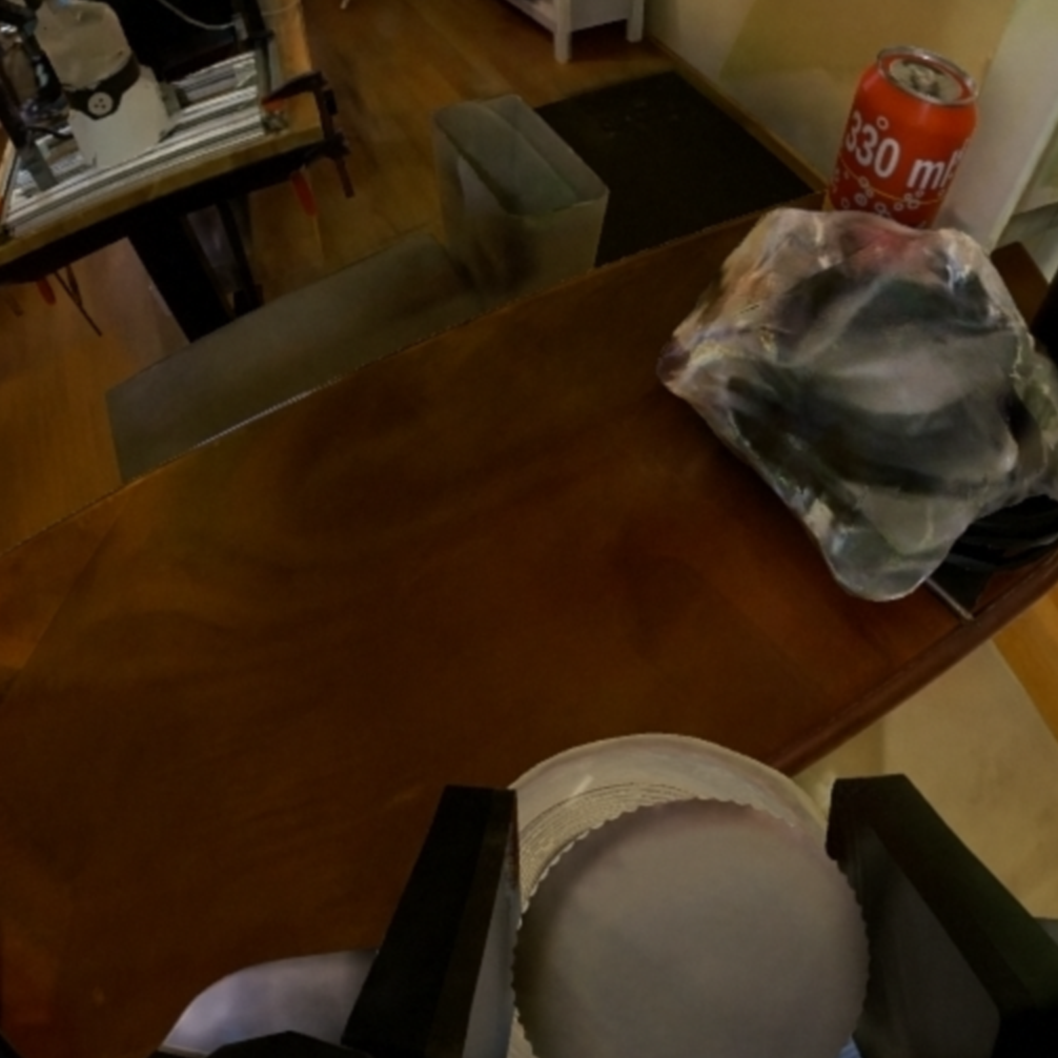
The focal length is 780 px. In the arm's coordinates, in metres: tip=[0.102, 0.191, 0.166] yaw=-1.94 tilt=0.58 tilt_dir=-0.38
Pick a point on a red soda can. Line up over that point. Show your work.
Red soda can: pixel (901, 112)
Spot straight below the gripper: (627, 877)
Gap right in the picture ≈ 0.142 m
Gap up in the picture ≈ 0.314 m
Picture right, in the arm's axes = (cos(yaw), sin(yaw)) = (cos(-1.94), sin(-1.94)) = (-0.361, -0.933)
Picture up, in the arm's axes = (-sin(yaw), cos(yaw)) = (0.933, -0.361)
Move = gap right × picture right + gap up × picture up = 0.142 × (-0.361, -0.933) + 0.314 × (0.933, -0.361) = (0.242, -0.246) m
New position = tip + move = (0.102, 0.191) + (0.242, -0.246) = (0.344, -0.055) m
Length of the move = √(0.242² + (-0.246)²) = 0.345 m
Lined up before the move (within 0.02 m)? 0.345 ≥ 0.02, so no
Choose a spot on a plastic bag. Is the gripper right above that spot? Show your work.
Plastic bag: pixel (962, 411)
Spot straight below the gripper: (627, 877)
Gap right in the picture ≈ 0.139 m
Gap up in the picture ≈ 0.163 m
Picture right, in the arm's axes = (cos(yaw), sin(yaw)) = (cos(-1.94), sin(-1.94)) = (-0.361, -0.933)
Picture up, in the arm's axes = (-sin(yaw), cos(yaw)) = (0.933, -0.361)
Move = gap right × picture right + gap up × picture up = 0.139 × (-0.361, -0.933) + 0.163 × (0.933, -0.361) = (0.102, -0.189) m
New position = tip + move = (0.102, 0.191) + (0.102, -0.189) = (0.204, 0.002) m
Length of the move = √(0.102² + (-0.189)²) = 0.215 m
Lined up (within 0.02 m)? 0.215 ≥ 0.02, so no
